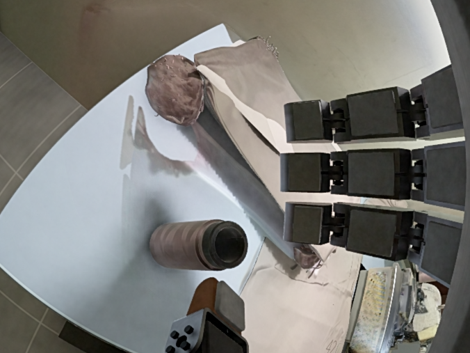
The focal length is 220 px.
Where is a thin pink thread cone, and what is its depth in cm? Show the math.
Pixel: (175, 247)
Edges: (198, 220), (198, 270)
Span in pixels = 270 - 220 = 50 px
Real span ≈ 3.4 cm
Depth = focal length · real span / span in pixels = 220 · 3.4 / 50 = 15.0 cm
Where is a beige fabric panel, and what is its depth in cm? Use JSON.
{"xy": [277, 138], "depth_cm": 26.6}
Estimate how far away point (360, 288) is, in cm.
41.1
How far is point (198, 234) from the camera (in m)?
0.135
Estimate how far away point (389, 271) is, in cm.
37.0
